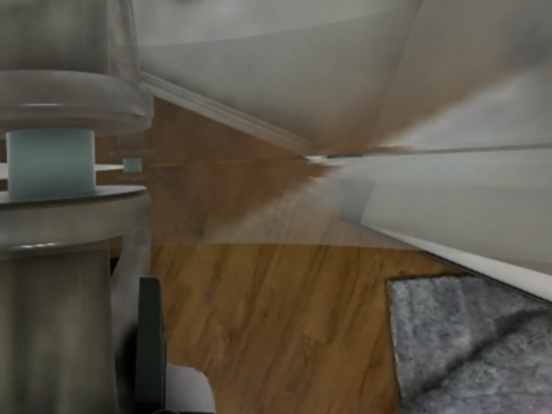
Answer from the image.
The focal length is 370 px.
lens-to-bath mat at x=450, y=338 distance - 150 centimetres.
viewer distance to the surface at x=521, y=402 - 152 centimetres.
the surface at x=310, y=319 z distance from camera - 135 centimetres.
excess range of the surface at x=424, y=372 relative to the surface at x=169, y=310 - 30 centimetres.
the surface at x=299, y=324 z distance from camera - 134 centimetres.
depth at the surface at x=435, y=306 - 147 centimetres.
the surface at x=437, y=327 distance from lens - 147 centimetres.
